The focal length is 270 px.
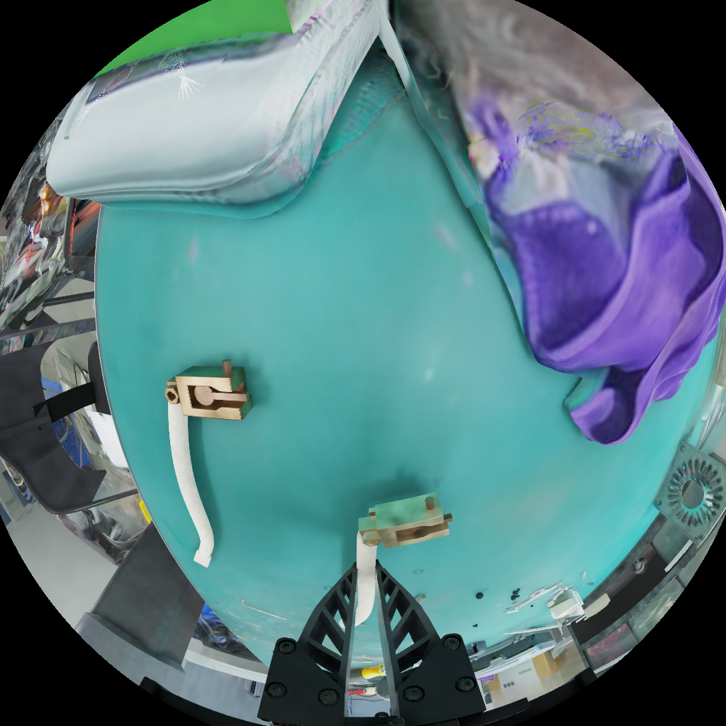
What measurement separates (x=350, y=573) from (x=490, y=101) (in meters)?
0.188

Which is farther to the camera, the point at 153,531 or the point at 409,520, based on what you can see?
the point at 153,531

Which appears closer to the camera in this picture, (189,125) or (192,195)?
(189,125)

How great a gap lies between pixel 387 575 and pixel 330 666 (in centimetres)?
5.1

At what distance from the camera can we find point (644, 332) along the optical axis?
0.065 metres

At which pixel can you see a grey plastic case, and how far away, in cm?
[218, 121], 3.6 cm

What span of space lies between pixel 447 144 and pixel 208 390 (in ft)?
0.404

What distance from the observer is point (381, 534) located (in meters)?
0.091

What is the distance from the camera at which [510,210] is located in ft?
0.222

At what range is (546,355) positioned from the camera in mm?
88

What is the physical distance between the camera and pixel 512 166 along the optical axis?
0.062 metres

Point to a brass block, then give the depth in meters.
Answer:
[400, 525], 0.089 meters

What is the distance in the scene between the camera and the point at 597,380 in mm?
93

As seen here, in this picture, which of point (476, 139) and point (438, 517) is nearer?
point (476, 139)

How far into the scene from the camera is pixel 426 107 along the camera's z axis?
0.060 metres

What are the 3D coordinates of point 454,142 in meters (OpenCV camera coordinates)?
(0.031, -0.074, 0.067)

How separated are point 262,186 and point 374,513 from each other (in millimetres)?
124

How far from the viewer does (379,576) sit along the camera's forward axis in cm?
9.5

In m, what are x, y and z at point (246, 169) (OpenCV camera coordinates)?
(-0.028, -0.046, 0.049)

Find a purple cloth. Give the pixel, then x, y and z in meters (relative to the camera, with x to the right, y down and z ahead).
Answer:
(600,237), at (0.076, -0.040, 0.056)
